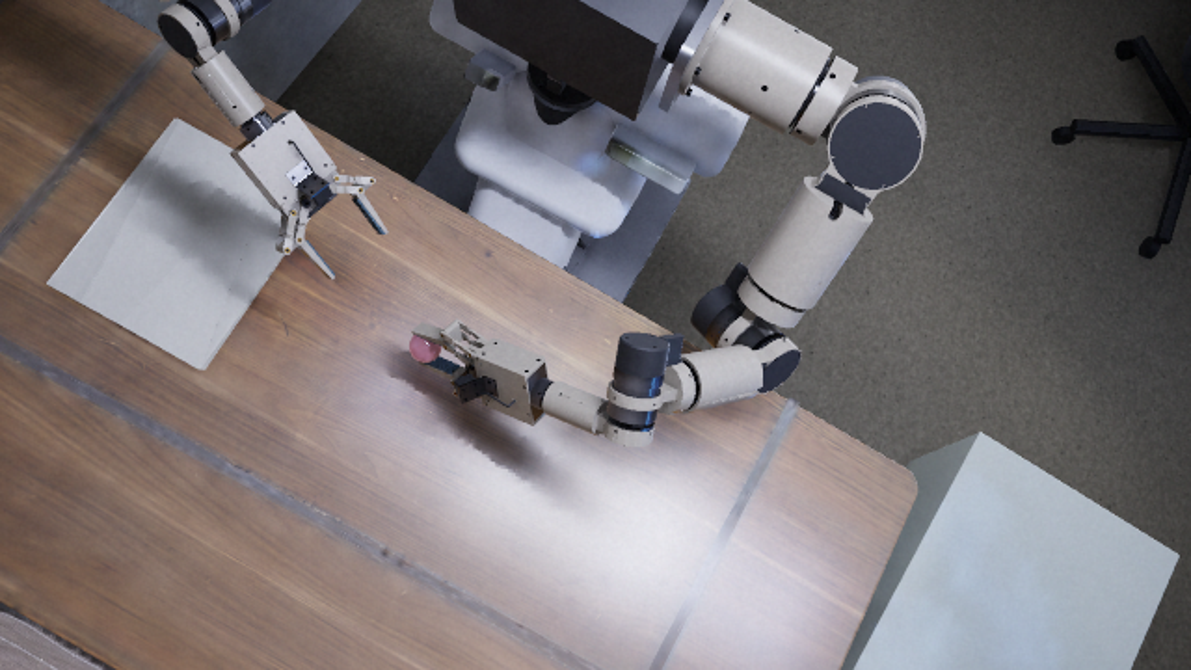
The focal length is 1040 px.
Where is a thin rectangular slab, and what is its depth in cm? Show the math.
Location: (162, 268)
Opposite edges: (111, 197), (254, 296)
Size in the image = √((254 − 111)² + (296 − 197)²) = 174 px
True size ≈ 24.1 cm
Distance from the camera = focal length × true size ÷ size in the image = 1040 × 24.1 ÷ 174 = 144.0 cm
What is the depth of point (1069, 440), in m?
2.508
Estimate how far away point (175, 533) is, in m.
1.310
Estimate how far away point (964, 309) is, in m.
2.570
